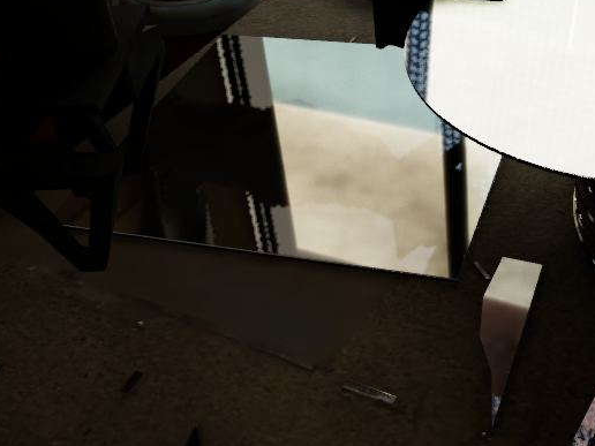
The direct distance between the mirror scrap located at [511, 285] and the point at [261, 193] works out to 21cm.
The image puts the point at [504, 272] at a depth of 62cm.
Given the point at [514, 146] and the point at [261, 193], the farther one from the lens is the point at [261, 193].
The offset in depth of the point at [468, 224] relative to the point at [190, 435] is 12cm.
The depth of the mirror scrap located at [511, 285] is 61cm.
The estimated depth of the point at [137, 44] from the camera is 49cm.
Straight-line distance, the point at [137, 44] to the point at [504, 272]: 28cm.
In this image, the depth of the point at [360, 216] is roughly 69cm.
